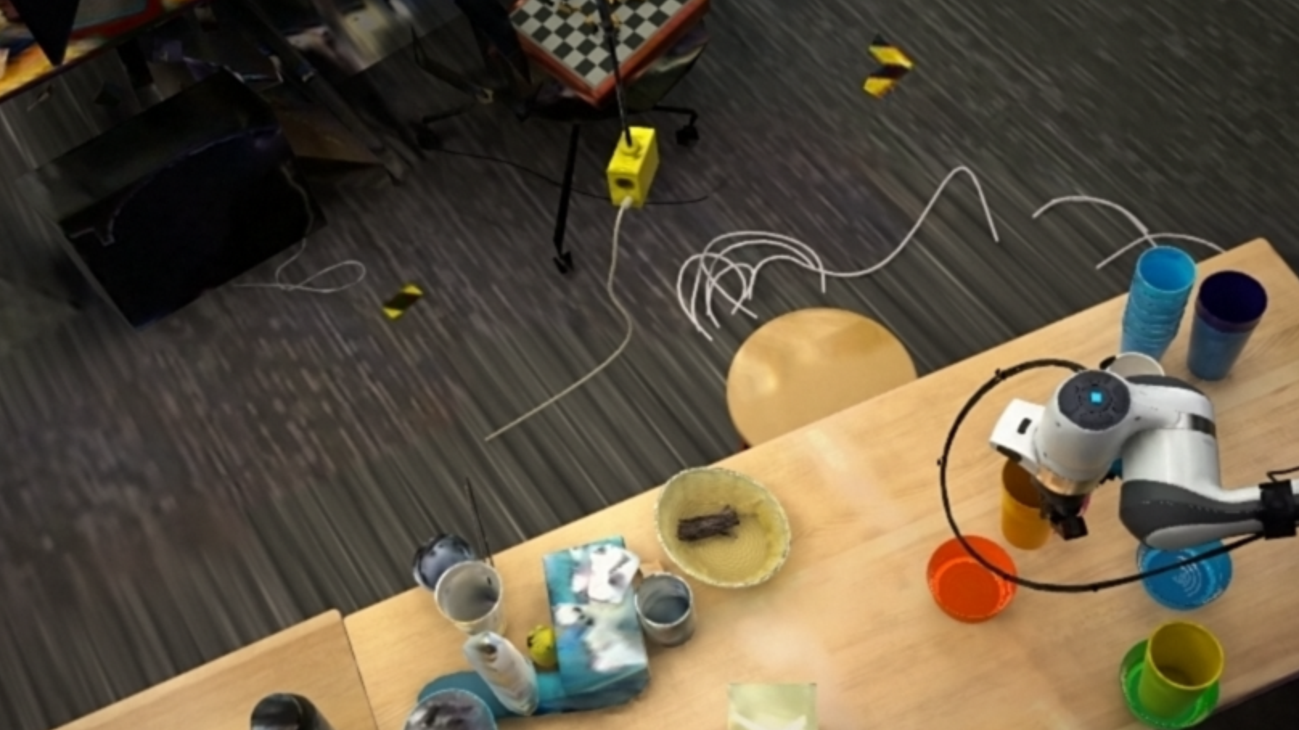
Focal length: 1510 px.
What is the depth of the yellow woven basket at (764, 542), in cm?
212.2
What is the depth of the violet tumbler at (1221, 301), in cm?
209.2
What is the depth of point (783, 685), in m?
1.899
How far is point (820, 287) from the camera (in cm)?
351.8
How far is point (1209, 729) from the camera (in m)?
2.842
